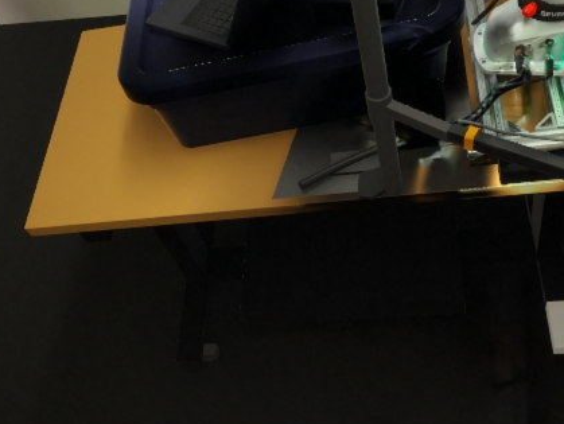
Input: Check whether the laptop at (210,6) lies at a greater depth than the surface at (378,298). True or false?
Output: False
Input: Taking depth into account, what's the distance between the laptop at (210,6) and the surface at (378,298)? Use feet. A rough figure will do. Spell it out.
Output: Three feet
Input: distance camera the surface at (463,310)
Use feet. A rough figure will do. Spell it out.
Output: Six feet
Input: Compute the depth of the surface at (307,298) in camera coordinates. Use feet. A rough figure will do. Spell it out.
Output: Six feet
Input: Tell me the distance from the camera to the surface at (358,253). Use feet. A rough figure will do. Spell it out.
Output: Seven feet
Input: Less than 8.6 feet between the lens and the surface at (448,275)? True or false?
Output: True
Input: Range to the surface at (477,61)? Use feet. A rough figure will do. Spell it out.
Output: Five feet
